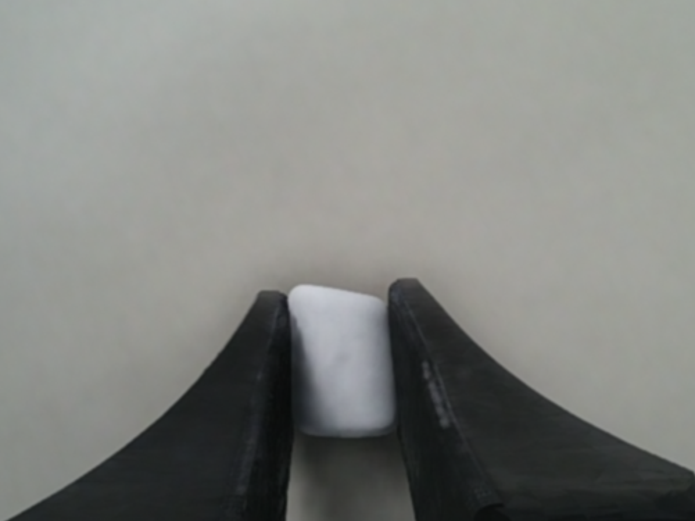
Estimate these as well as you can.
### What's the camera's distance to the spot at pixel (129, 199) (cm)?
Maybe 13.3 centimeters.

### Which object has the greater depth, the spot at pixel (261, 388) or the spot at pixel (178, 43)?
The spot at pixel (178, 43) is more distant.

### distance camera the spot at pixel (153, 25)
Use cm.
About 13.7 centimeters.

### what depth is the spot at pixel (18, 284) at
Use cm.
13.1 centimeters, roughly.

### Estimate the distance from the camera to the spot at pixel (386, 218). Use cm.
13.4 centimeters from the camera.

